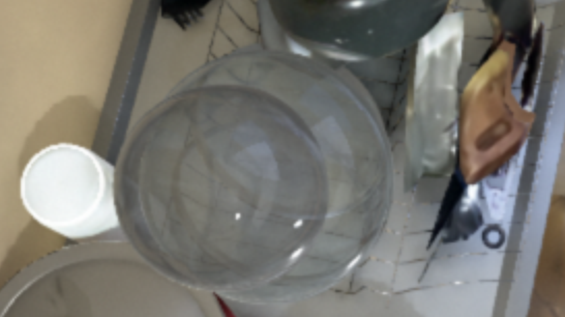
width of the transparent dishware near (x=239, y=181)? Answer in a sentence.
The span of the transparent dishware near (x=239, y=181) from edge to edge is 184 mm.

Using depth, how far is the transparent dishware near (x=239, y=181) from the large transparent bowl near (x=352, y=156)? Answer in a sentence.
The distance from the transparent dishware near (x=239, y=181) to the large transparent bowl near (x=352, y=156) is 139 mm.

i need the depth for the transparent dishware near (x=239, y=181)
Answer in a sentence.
From where the picture was taken, the transparent dishware near (x=239, y=181) is about 687 mm away.

